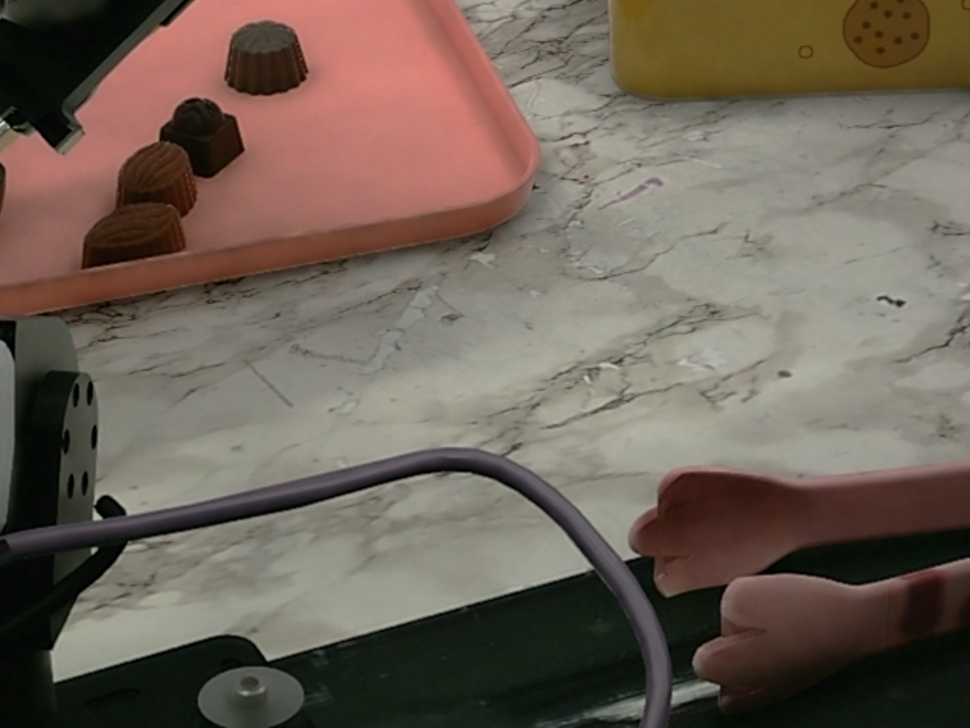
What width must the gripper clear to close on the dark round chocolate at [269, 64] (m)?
0.03 m
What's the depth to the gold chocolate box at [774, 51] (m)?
1.70 m
